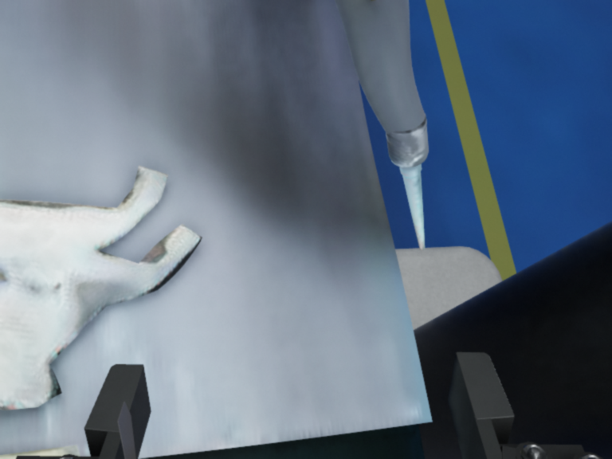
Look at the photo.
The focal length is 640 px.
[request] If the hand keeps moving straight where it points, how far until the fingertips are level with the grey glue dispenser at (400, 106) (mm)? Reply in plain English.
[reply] Approx. 140 mm.
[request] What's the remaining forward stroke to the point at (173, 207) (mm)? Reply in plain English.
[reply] 180 mm in the pointing direction.
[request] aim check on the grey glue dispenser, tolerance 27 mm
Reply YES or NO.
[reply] NO
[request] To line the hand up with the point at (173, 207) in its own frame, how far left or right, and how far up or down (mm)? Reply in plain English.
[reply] Move 67 mm left and 52 mm down.
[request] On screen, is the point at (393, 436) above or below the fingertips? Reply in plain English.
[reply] In the photo, the point at (393, 436) is below the fingertips.
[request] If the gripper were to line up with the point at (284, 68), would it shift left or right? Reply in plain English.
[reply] I'm going with left.
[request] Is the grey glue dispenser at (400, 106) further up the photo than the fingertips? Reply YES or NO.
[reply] YES.
